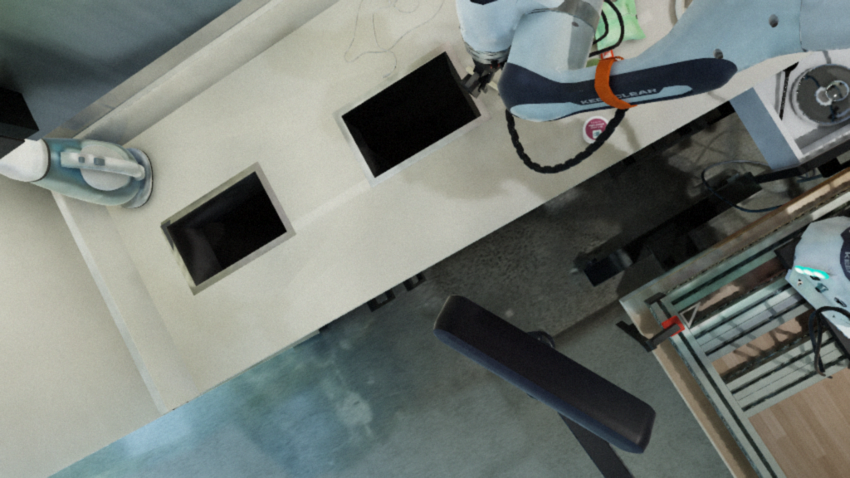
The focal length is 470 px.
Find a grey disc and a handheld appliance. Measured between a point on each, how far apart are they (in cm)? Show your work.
Grey disc: at (830, 92), depth ≈ 97.9 cm
Handheld appliance: at (60, 170), depth ≈ 87.2 cm
Difference in the image plane ≈ 152.4 cm
Depth difference = 97.9 - 87.2 = 10.7 cm
Straight-line distance = √(difference in the image plane² + depth difference²) = √(152.4² + 10.7²) = 152.8 cm
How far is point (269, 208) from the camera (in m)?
1.536
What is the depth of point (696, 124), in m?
1.008
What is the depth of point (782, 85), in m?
1.031
